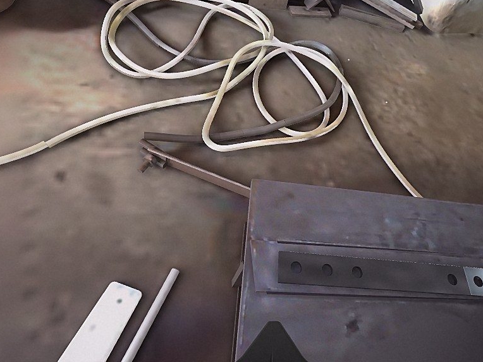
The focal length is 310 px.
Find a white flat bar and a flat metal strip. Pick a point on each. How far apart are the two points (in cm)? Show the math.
White flat bar: at (92, 348), depth ≈ 32.5 cm
Flat metal strip: at (310, 266), depth ≈ 31.2 cm
Difference across the image ≈ 24.4 cm
Depth difference = 32.5 - 31.2 = 1.3 cm
Distance = √(difference across the image² + depth difference²) = √(24.4² + 1.3²) = 24.4 cm
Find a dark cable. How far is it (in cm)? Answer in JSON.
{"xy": [289, 120], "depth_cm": 52.3}
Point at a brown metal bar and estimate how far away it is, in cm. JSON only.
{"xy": [152, 157], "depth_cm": 43.8}
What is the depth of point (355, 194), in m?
0.381
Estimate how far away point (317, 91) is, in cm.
59.8
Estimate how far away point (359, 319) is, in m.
0.305
